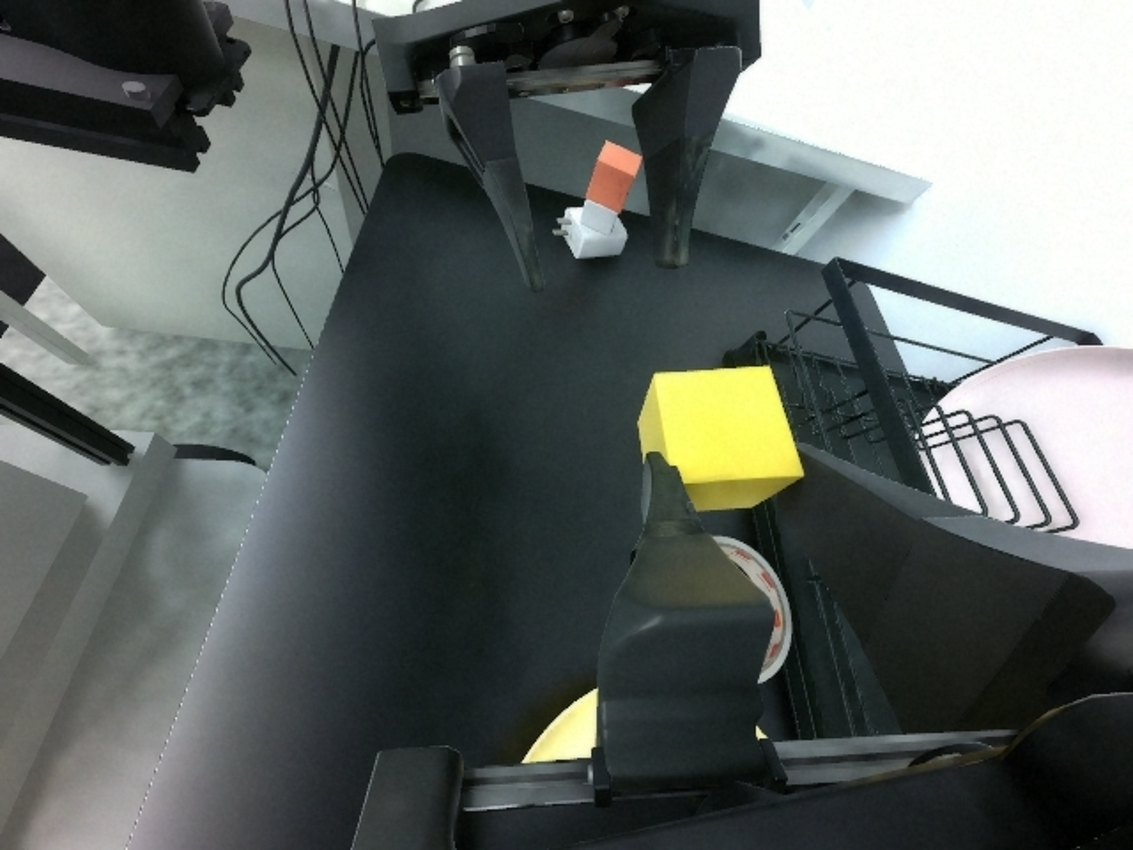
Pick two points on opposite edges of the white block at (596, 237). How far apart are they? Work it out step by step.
Physical size ≈ 6.7 cm
Edges: (561, 227), (624, 246)
Size in the image = √((624 - 561)² + (246 - 227)²) = 66 px
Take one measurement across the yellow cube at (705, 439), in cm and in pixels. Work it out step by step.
Physical size ≈ 4.6 cm
Edges: (641, 444), (791, 434)
Size in the image = √((791 - 641)² + (444 - 434)²) = 150 px
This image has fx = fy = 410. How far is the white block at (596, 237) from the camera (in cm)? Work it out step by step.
Depth = focal length · physical size / size in the image = 410 · 6.7 / 66 = 41.6 cm
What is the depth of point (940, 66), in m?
0.521
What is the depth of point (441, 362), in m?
0.317
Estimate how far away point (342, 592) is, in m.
0.233
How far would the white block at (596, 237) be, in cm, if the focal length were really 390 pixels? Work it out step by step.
Depth = focal length · physical size / size in the image = 390 · 6.7 / 66 = 39.6 cm
